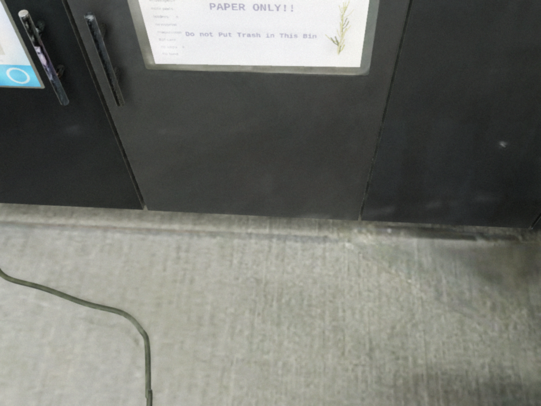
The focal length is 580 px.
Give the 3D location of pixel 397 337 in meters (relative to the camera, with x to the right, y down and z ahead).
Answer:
(0.235, 0.248, 1.066)

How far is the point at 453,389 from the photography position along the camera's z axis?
101.5cm

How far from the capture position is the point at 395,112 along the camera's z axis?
817 millimetres

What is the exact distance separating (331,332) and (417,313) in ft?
0.55

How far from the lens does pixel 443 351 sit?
105.1 centimetres

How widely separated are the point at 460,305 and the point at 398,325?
0.422 ft

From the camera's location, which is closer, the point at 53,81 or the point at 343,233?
the point at 53,81

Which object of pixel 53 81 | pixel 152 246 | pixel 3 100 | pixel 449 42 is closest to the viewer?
pixel 449 42

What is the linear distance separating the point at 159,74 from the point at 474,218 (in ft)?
2.03

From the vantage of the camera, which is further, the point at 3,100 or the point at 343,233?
the point at 343,233

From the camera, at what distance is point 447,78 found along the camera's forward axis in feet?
2.48

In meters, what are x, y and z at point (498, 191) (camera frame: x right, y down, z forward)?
(0.384, -0.019, 0.970)

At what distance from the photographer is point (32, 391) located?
1.03 m

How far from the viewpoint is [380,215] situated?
1061 millimetres

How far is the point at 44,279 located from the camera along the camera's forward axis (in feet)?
3.74

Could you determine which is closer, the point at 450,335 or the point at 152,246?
the point at 450,335

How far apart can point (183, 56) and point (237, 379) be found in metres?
0.58

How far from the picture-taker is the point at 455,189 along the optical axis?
973mm

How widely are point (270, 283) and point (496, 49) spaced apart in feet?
2.00

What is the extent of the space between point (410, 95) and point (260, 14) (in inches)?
9.43

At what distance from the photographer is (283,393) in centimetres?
101.7

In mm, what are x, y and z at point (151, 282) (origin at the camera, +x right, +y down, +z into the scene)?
(-234, 156, 1133)

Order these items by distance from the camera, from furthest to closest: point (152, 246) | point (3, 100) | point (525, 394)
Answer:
1. point (152, 246)
2. point (525, 394)
3. point (3, 100)
